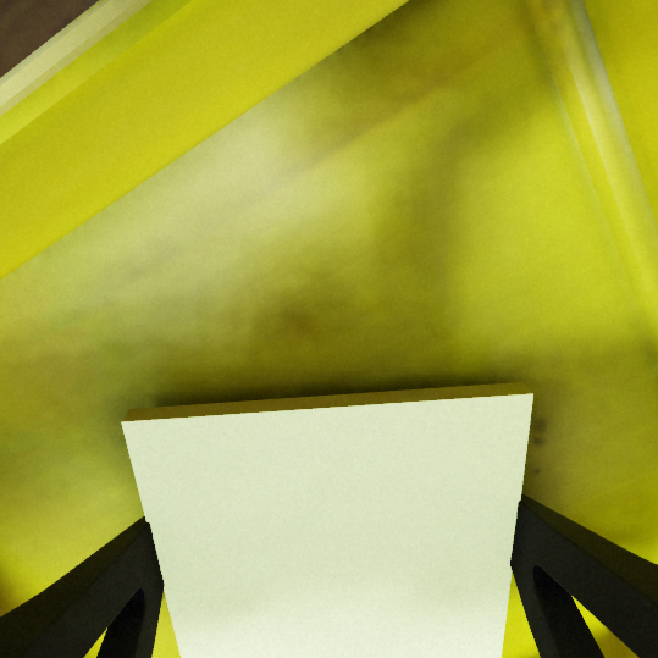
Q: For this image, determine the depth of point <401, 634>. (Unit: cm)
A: I'd estimate 11.8 cm.
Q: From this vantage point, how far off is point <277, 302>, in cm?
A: About 10.0 cm.
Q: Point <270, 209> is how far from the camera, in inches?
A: Its depth is about 3.7 in.
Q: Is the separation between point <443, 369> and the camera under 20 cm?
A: yes
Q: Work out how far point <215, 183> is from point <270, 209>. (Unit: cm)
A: About 1.1 cm, straight-line.
